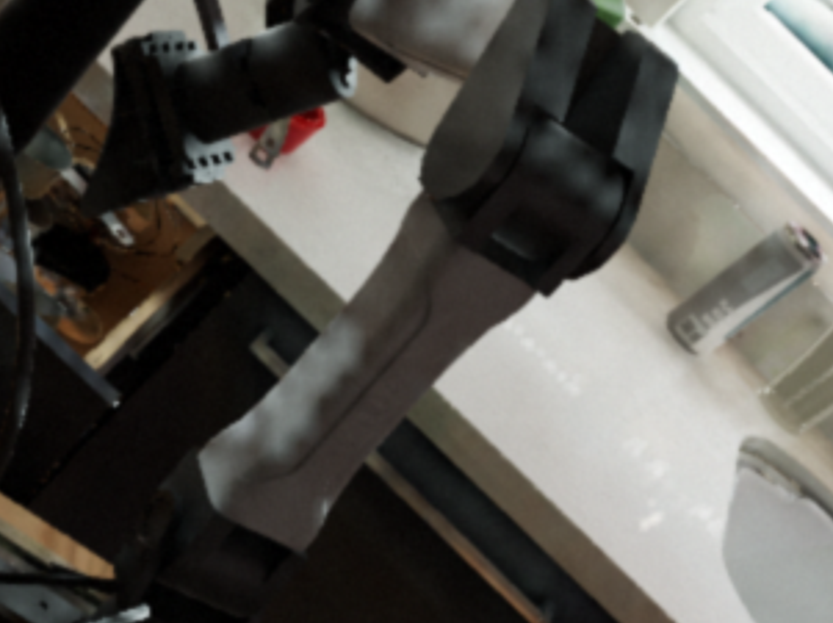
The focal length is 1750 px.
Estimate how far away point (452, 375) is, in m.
1.411
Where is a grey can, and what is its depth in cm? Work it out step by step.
Position in the image: (751, 281)
Edge pixels: (677, 340), (813, 238)
Apparent size = sqrt((813 - 677)^2 + (340 - 238)^2) = 170 px
Actual size: about 16.3 cm
Distance from the camera = focal length * actual size / apparent size = 1750 * 16.3 / 170 = 167.8 cm
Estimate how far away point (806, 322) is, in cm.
187.1
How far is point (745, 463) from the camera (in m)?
1.795
